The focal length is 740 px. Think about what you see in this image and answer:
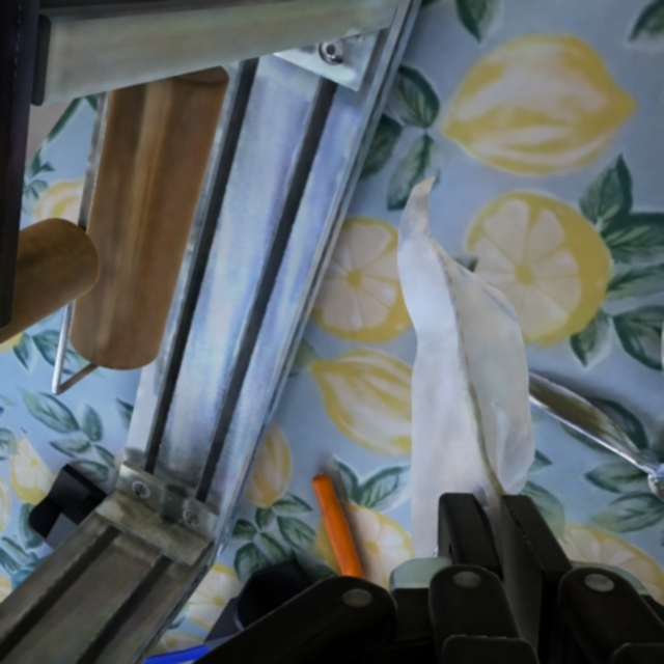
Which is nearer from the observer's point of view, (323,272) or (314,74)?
(314,74)

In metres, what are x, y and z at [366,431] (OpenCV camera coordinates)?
(0.022, 0.062, 0.463)

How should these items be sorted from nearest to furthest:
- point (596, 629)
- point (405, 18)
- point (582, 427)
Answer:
point (596, 629), point (405, 18), point (582, 427)

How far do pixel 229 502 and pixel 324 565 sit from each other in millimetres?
98

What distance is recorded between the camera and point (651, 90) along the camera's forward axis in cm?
32.8

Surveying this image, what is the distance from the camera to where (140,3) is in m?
0.15

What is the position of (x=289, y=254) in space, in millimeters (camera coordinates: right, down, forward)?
(-22, -40, 381)

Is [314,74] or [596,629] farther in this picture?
[314,74]

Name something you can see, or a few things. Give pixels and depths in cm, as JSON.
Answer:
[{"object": "orange handled utensil", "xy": [329, 510], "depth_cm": 48.8}, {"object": "metal utensil", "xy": [584, 421], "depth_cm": 39.9}, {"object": "white napkin", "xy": [491, 426], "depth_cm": 21.8}]

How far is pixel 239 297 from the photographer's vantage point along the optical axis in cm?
40.4

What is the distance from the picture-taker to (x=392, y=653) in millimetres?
110

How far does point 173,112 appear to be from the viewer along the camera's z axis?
0.729 ft

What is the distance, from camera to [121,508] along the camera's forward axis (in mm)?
489

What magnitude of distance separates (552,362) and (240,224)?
0.18m

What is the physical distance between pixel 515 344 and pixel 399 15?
0.526ft

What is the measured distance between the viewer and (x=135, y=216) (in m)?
0.24

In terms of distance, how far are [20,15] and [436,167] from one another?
11.03 inches

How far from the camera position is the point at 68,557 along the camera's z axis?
1.485 feet
